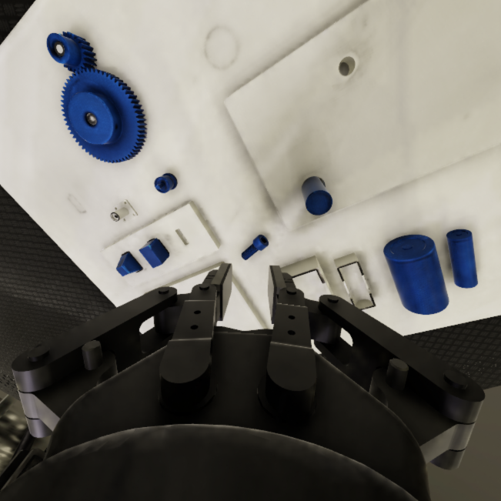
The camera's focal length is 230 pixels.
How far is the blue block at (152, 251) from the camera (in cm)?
21.2
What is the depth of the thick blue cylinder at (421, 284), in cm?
18.3
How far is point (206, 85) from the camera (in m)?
0.161
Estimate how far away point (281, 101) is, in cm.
14.7
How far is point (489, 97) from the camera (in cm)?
13.2
